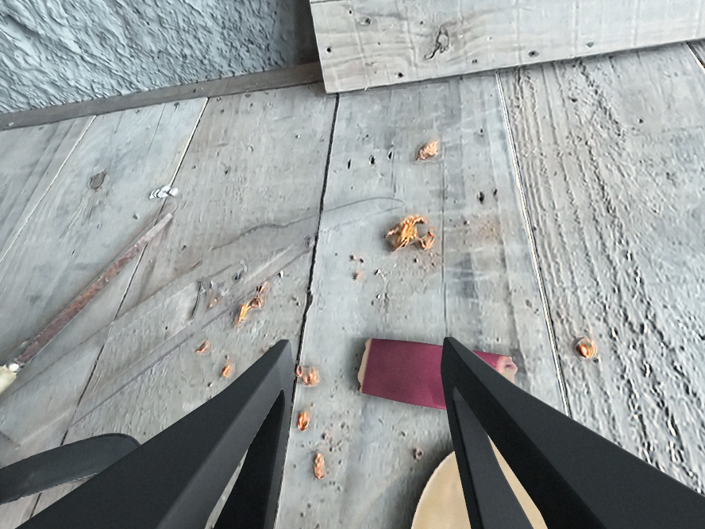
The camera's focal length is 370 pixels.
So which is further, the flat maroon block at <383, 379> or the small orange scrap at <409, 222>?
small orange scrap
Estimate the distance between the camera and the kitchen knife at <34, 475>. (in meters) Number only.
0.203
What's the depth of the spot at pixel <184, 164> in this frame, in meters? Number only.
0.485
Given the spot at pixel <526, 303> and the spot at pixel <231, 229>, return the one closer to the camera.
spot at pixel <526, 303>
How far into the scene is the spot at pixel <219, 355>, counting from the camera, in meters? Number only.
0.329
